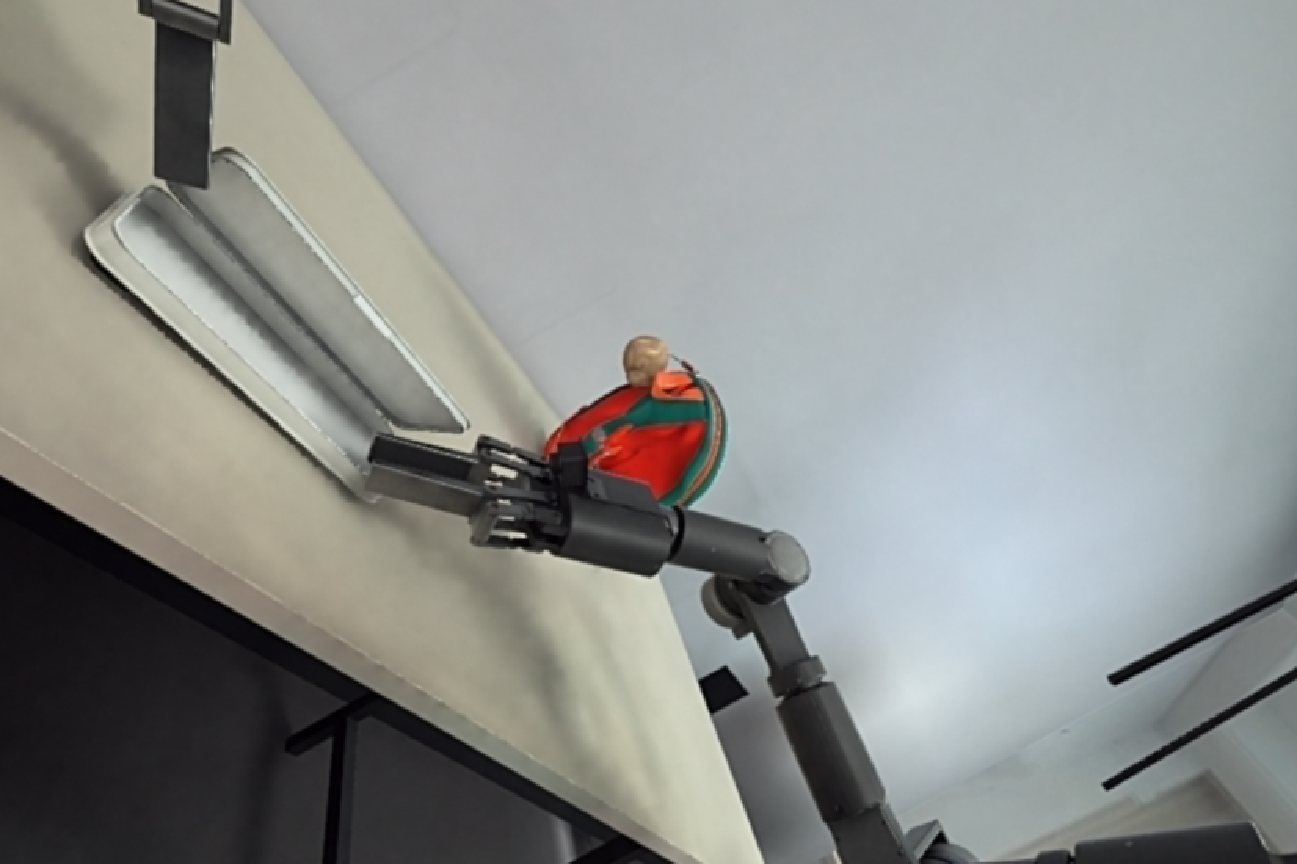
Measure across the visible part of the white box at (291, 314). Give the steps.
True size ≈ 8.6 cm
Endpoints: (222, 373), (344, 270)
Apparent size = √((344 - 222)² + (373 - 270)²) = 160 px
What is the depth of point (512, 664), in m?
0.536
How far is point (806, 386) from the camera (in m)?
1.406
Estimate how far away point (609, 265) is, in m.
1.115
